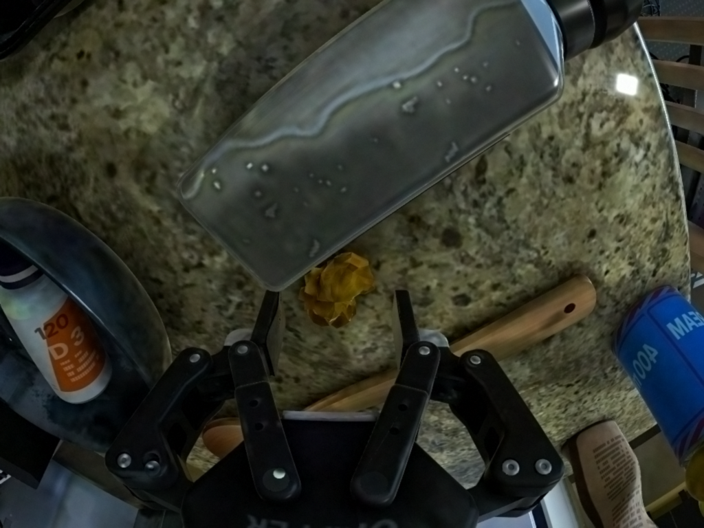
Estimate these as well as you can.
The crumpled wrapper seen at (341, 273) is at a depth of 0.170 meters.
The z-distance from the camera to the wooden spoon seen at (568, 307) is 0.193 meters.
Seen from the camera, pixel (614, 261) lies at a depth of 0.187 meters.
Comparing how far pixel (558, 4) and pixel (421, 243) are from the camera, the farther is pixel (421, 243).
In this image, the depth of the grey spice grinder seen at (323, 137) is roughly 0.096 meters.
